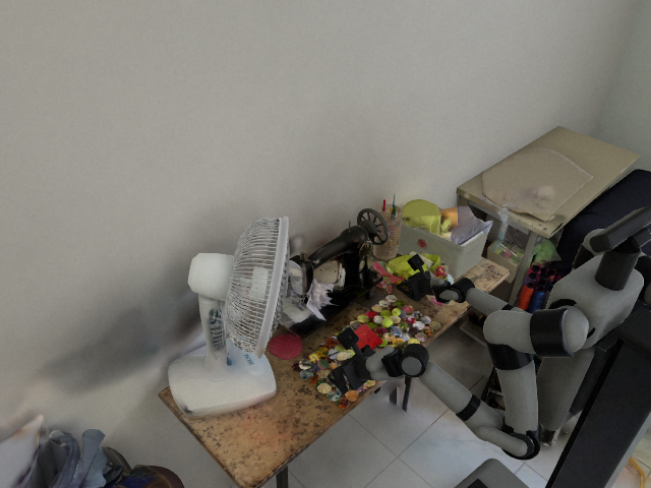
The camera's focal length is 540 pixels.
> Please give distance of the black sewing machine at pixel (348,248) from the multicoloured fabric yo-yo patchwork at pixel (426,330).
0.35 metres.
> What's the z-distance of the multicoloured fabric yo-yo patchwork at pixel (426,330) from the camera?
1.67 metres.
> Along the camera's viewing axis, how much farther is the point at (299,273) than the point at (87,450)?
0.29 metres.
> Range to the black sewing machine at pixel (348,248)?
1.67 metres.
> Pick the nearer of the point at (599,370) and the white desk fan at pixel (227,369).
The point at (599,370).
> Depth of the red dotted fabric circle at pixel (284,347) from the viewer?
1.61 metres.
